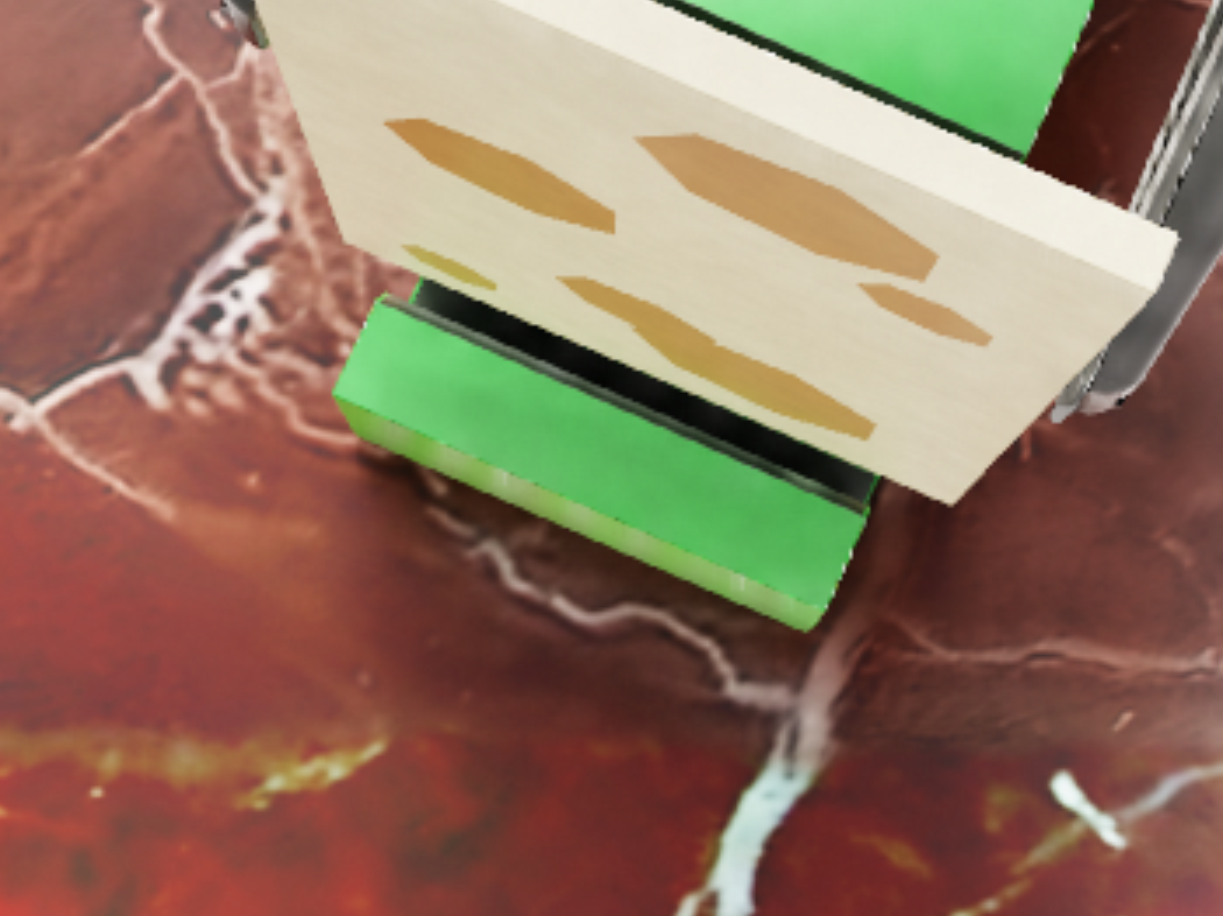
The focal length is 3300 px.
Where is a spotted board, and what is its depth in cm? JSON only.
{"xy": [616, 117], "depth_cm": 26.2}
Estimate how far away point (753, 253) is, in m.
0.291
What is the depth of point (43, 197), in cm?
42.6
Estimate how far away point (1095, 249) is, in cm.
24.6
